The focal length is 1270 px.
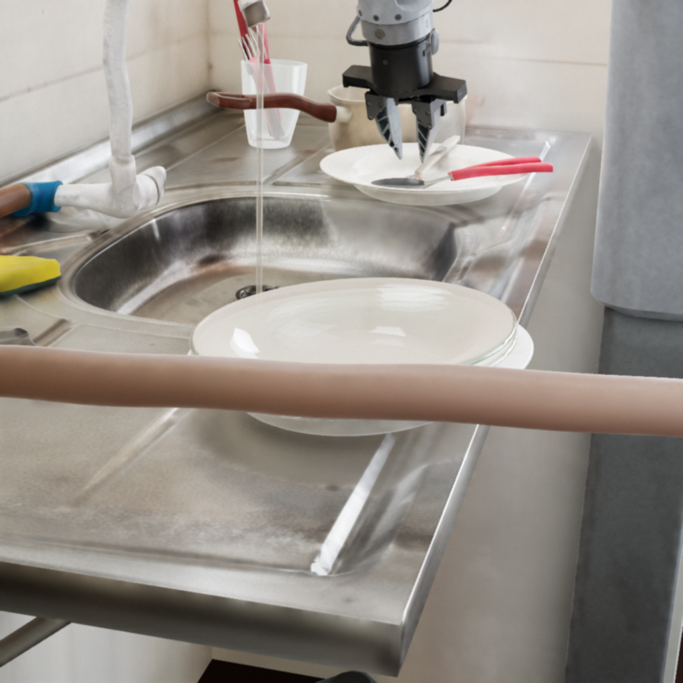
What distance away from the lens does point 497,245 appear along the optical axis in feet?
4.096

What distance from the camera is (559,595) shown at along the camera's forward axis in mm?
1964

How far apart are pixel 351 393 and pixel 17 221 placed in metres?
0.768

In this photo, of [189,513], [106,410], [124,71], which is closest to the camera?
[189,513]

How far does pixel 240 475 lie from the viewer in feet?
2.473

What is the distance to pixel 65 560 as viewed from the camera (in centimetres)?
63.8

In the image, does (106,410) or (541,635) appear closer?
(106,410)

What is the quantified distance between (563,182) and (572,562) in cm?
72.9

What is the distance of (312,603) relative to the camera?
604 millimetres

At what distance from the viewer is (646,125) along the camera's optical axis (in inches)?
42.72

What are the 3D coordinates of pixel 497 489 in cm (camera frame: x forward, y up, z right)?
(193.2, -22.5, 23.7)

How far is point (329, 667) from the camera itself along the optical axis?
2113 mm

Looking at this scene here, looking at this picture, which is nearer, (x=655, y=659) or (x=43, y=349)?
(x=43, y=349)

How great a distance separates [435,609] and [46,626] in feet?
4.132

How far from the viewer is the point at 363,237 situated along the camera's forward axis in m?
1.414

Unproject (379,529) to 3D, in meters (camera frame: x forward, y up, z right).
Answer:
(0.694, -0.103, 0.021)

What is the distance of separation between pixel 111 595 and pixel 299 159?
3.380 feet

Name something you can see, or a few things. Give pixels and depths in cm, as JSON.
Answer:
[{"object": "flat handled fork", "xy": [432, 161], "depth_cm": 147.0}, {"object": "red handled spoon", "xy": [523, 167], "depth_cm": 137.5}, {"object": "steel sink basin", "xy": [198, 245], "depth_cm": 139.8}, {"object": "brown pipe", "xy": [183, 377], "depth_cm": 58.2}, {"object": "white tap gooseneck", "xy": [117, 17], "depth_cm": 117.7}]
